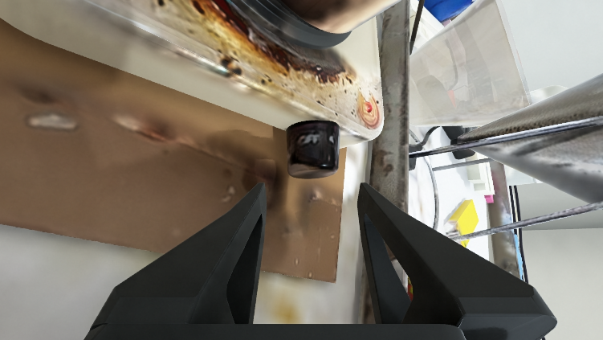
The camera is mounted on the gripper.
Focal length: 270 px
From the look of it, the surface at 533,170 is 20.8 cm from the camera.
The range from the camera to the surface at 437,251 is 6.9 cm.
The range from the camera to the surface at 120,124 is 11.4 cm.
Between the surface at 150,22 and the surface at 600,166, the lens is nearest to the surface at 150,22.
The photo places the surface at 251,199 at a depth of 10.3 cm.
